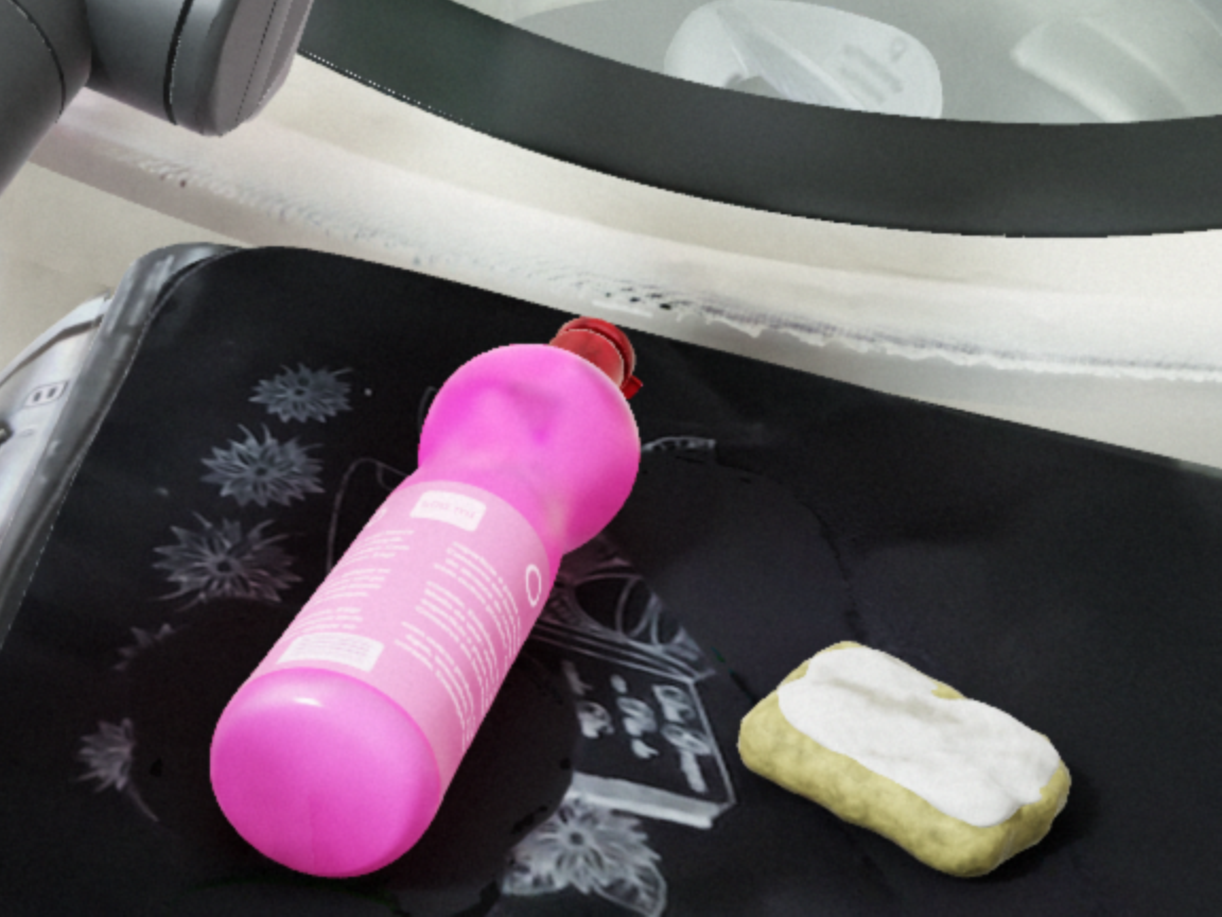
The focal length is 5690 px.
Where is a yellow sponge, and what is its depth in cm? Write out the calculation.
Position in the image: (841, 724)
Edge pixels: (776, 688), (1047, 832)
Apparent size = √((1047 − 776)² + (832 − 688)²) = 307 px
Actual size ≈ 9.5 cm
Distance from the camera = focal length × actual size ÷ apparent size = 5690 × 9.5 ÷ 307 = 176.1 cm
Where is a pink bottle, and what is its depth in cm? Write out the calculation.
Position in the image: (505, 446)
Edge pixels: (358, 536), (521, 644)
Apparent size = √((521 − 358)² + (644 − 536)²) = 196 px
Actual size ≈ 6.0 cm
Distance from the camera = focal length × actual size ÷ apparent size = 5690 × 6.0 ÷ 196 = 174.2 cm
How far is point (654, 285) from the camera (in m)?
2.115
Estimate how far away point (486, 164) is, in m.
2.139
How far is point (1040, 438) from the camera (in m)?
1.952
